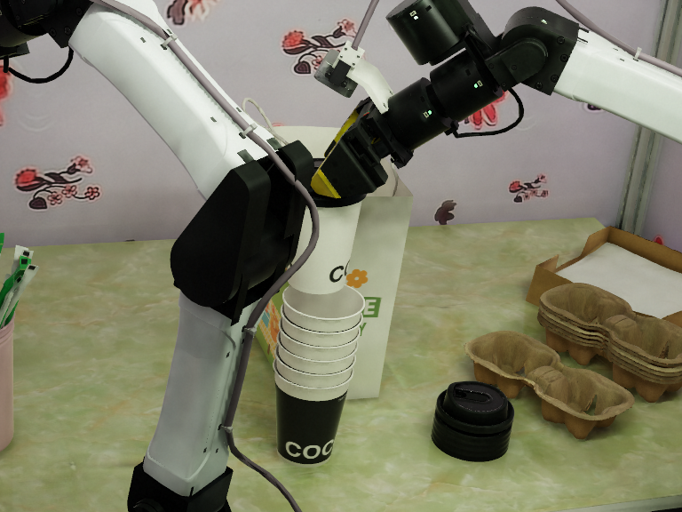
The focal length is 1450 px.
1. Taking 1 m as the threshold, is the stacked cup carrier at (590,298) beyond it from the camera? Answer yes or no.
yes
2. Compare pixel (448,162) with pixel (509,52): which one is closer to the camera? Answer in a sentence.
Pixel (509,52) sits closer.
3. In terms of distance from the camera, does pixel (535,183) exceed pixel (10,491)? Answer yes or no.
yes
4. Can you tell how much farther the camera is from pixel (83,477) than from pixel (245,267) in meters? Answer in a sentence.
My estimate is 0.40 m.
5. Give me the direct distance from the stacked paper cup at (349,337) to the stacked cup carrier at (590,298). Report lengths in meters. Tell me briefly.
About 0.50 m.
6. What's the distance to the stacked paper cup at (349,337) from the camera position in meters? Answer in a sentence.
The depth is 1.53 m.
